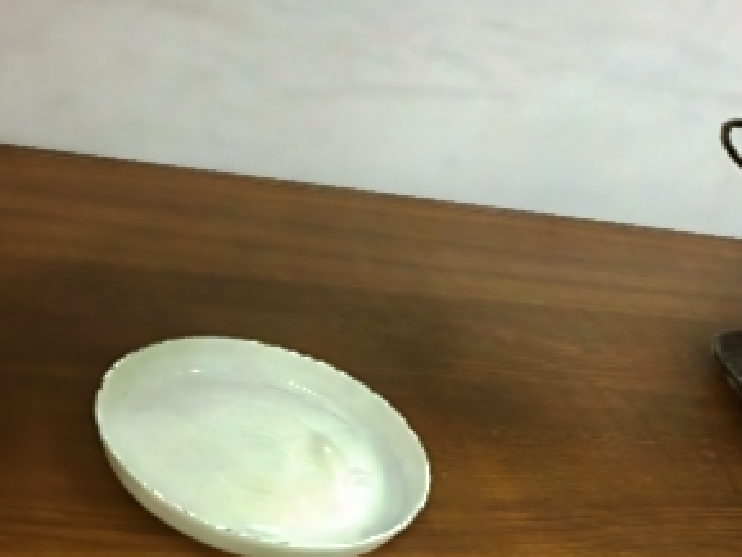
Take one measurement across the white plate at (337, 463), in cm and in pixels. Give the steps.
Real size ~ 18.3 cm
Edges: (98, 398), (420, 505)
Size in the image = sqrt((420 - 98)**2 + (505 - 398)**2) = 339 px
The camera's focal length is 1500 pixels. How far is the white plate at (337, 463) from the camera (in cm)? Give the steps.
Depth = focal length * real size / size in the image = 1500 * 18.3 / 339 = 81.0 cm
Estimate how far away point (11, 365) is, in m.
0.829
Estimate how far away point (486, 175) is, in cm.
118.5
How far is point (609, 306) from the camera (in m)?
1.127
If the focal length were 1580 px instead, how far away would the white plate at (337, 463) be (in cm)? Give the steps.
Depth = focal length * real size / size in the image = 1580 * 18.3 / 339 = 85.3 cm
